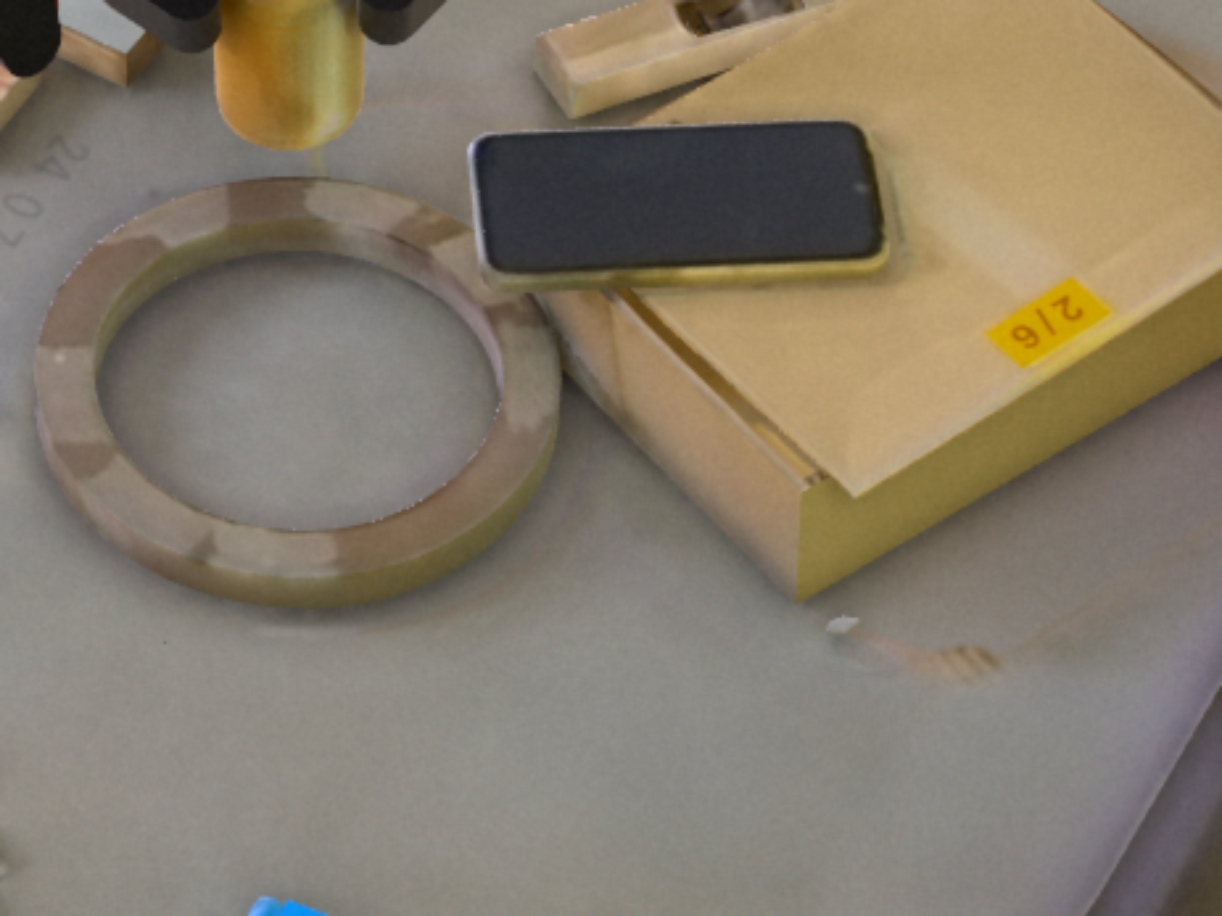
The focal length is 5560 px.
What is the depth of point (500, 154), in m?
2.247
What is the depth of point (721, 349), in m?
2.191
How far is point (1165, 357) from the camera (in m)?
2.247
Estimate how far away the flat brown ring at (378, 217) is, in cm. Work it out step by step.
True span ≈ 21.1 cm
Edges: (34, 393), (559, 393)
Span in the image = 559 − 34 = 525 px
Depth = focal length × true span / span in the image = 5560 × 21.1 / 525 = 223.5 cm
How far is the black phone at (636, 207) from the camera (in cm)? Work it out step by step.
True span ≈ 16.4 cm
Edges: (472, 214), (881, 197)
Span in the image = √((881 − 472)² + (214 − 197)²) = 409 px
Depth = focal length × true span / span in the image = 5560 × 16.4 / 409 = 222.9 cm
